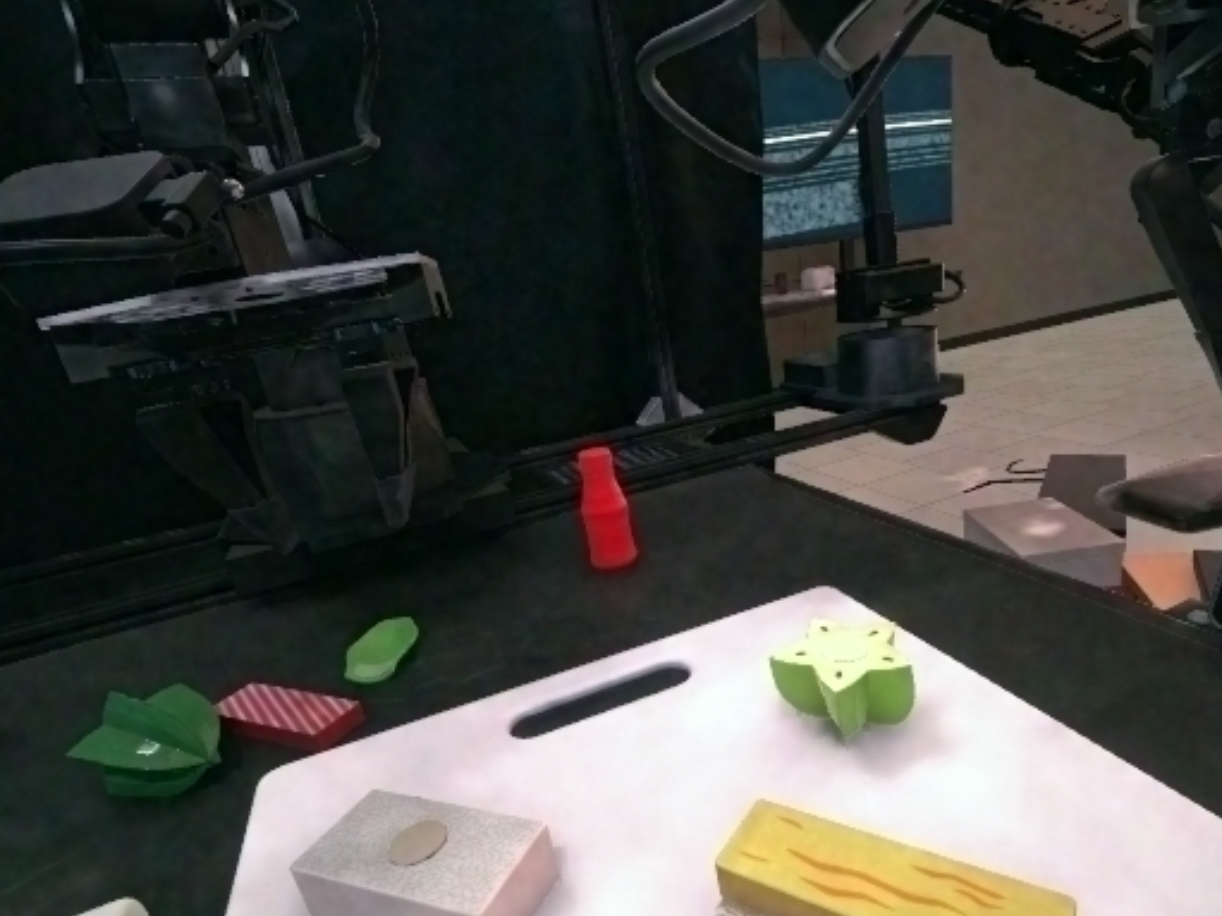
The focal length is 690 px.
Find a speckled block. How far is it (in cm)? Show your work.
Position in the image: (489, 859)
Edge pixels: (320, 838), (542, 903)
Span in the image = sqrt((542 - 320)**2 + (903 - 838)**2) = 231 px
Physical span ~ 7.1 cm
Depth = focal length * physical span / span in the image = 690 * 7.1 / 231 = 21.2 cm
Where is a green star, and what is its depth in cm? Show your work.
Position in the image: (845, 673)
Edge pixels: (780, 693), (906, 657)
Span in the image = sqrt((906 - 780)**2 + (693 - 657)**2) = 131 px
Physical span ~ 4.8 cm
Depth = focal length * physical span / span in the image = 690 * 4.8 / 131 = 25.3 cm
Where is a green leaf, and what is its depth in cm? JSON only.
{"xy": [402, 634], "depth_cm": 38.4}
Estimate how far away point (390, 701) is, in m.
0.330
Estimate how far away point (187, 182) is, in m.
0.209
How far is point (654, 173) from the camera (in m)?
0.735
